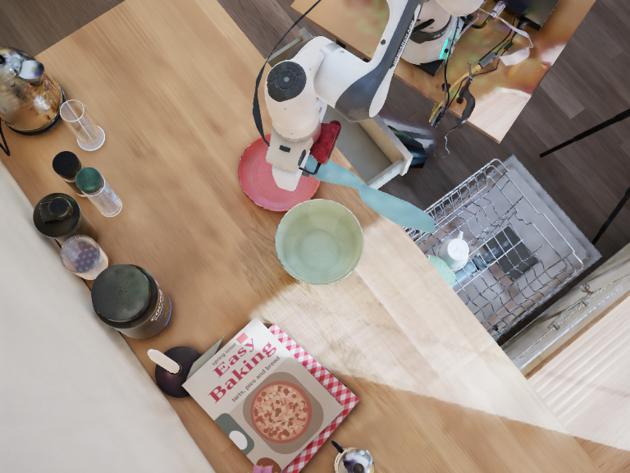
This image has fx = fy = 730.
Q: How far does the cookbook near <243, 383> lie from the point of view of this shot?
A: 1.57 m
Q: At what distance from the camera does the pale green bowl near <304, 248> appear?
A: 1.67 m
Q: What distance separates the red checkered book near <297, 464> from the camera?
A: 1.53 m
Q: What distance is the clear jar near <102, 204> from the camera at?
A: 1.59 m
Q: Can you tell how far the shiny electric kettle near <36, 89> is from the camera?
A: 1.60 m
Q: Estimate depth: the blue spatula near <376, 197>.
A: 1.51 m
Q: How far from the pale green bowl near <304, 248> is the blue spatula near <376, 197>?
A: 0.25 m
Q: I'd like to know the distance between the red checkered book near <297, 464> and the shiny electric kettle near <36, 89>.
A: 0.99 m
